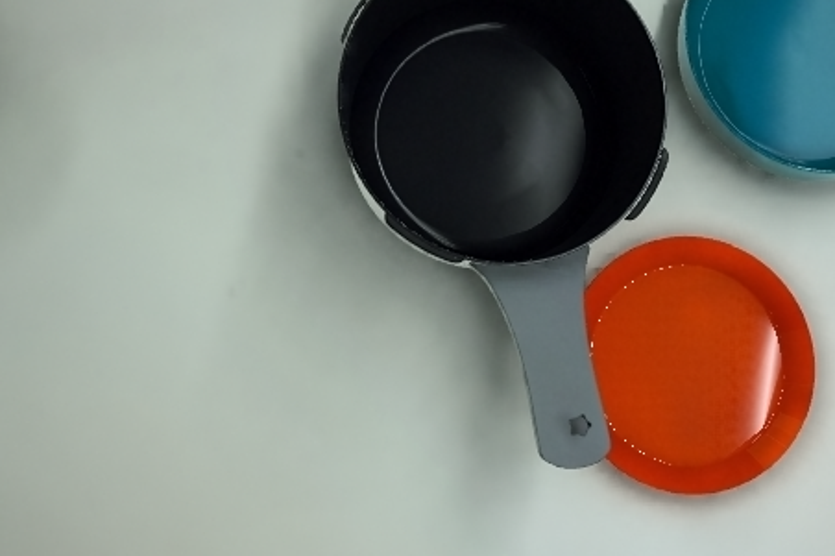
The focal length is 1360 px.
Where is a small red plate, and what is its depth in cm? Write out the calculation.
Location: (695, 372)
Endpoints: (685, 236), (721, 491)
Size in pixels = √((721 - 685)² + (491 - 236)²) = 258 px
Physical size ≈ 9.9 cm
Depth = focal length · physical size / size in pixels = 1360 · 9.9 / 258 = 52.2 cm
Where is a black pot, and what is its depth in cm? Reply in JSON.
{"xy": [490, 152], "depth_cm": 53.9}
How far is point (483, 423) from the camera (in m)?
0.527
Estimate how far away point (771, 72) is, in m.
0.561
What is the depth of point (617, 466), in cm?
51.7
